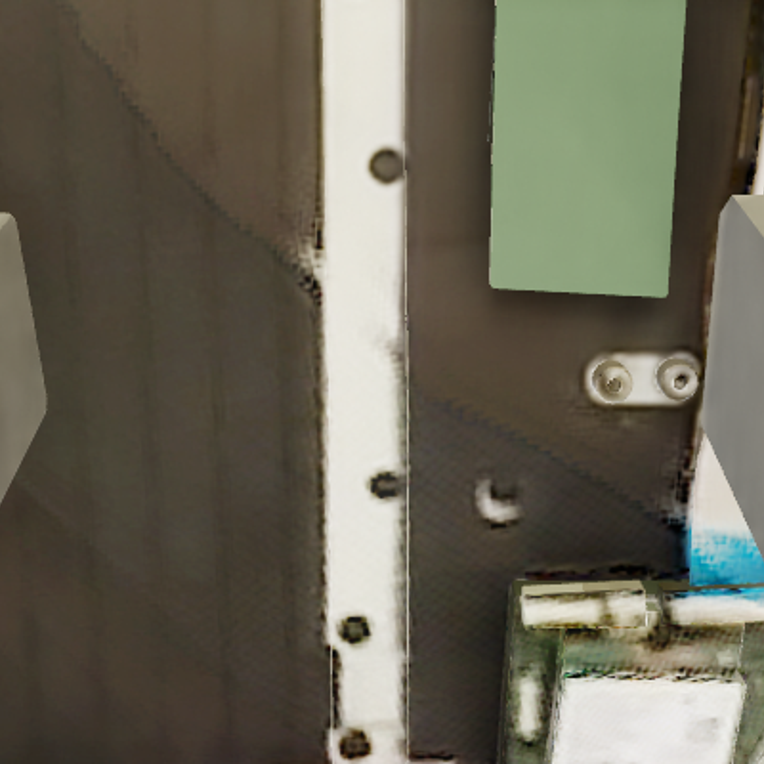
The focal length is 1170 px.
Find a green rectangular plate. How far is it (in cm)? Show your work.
Position in the image: (610, 125)
Endpoints: (487, 138), (675, 149)
Size in pixels = √((675 - 487)² + (149 - 138)²) = 188 px
Actual size ≈ 2.0 cm
Depth = focal length · actual size / size in pixels = 1170 · 2.0 / 188 = 12.4 cm
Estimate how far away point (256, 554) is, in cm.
14.2
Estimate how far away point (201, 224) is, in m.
0.131
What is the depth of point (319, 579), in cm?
14.2
